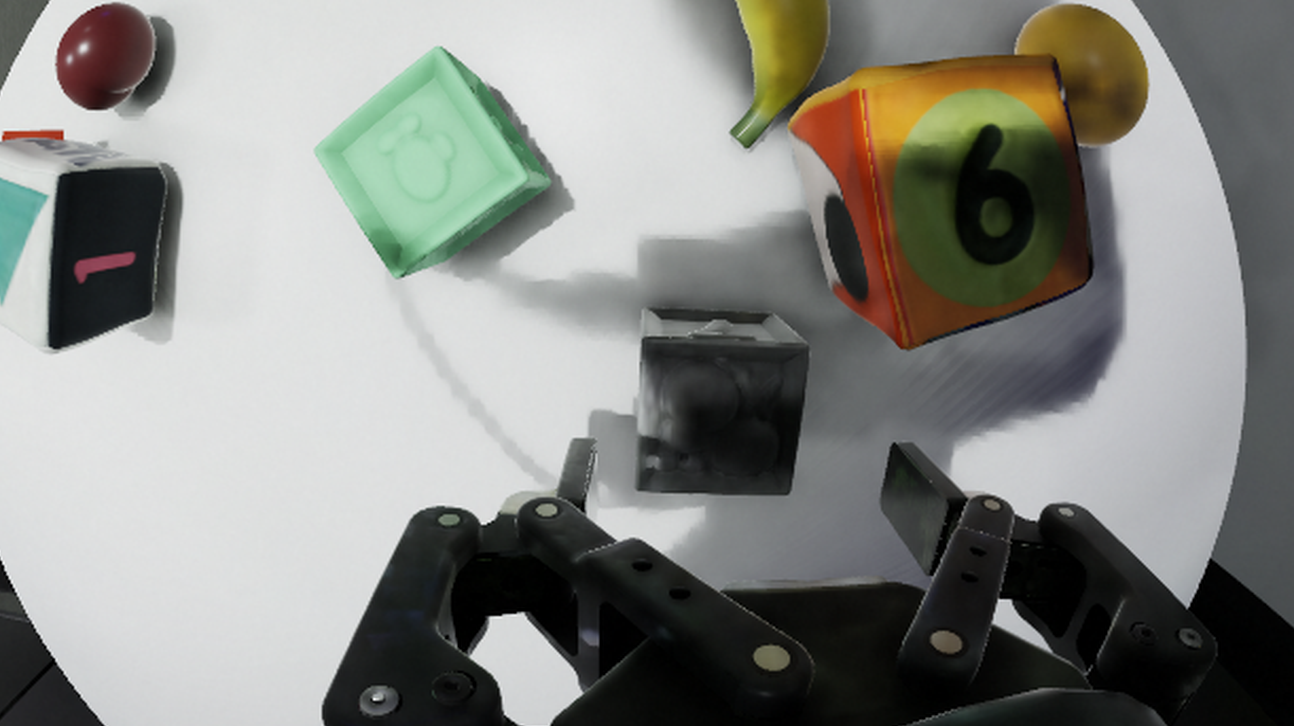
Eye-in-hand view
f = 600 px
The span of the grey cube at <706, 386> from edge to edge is 0.05 meters.
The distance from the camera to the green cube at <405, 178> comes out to 0.17 meters.
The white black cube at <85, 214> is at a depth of 0.17 meters.
